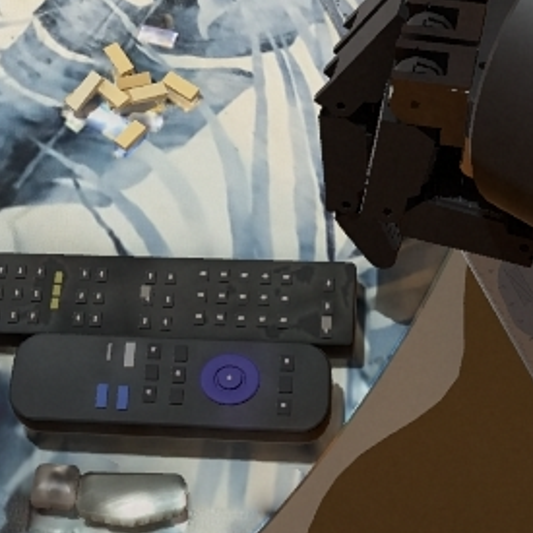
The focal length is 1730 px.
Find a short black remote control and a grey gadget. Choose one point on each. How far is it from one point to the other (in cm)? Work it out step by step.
Short black remote control: pixel (61, 378), depth ≈ 75.6 cm
Grey gadget: pixel (92, 497), depth ≈ 73.5 cm
Offset across the image ≈ 4.8 cm
Depth offset = 75.6 - 73.5 = 2.1 cm
Straight-line distance = √(offset across the image² + depth offset²) = √(4.8² + 2.1²) = 5.2 cm
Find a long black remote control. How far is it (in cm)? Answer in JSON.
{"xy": [305, 297], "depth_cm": 76.7}
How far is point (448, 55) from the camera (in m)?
0.625
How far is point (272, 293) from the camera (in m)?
0.770
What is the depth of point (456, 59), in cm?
62.1
